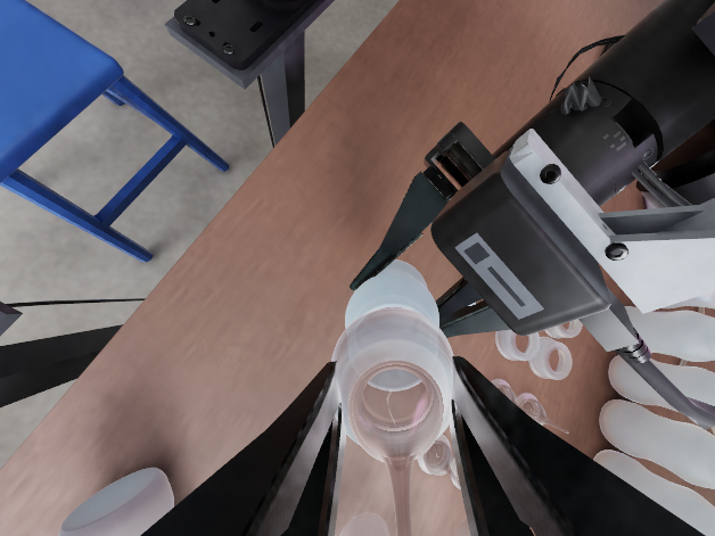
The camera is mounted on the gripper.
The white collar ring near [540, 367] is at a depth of 11 inches.
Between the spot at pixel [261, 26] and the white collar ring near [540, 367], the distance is 17 inches.
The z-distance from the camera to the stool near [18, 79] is 19 inches.
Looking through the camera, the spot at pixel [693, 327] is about 9 inches away.
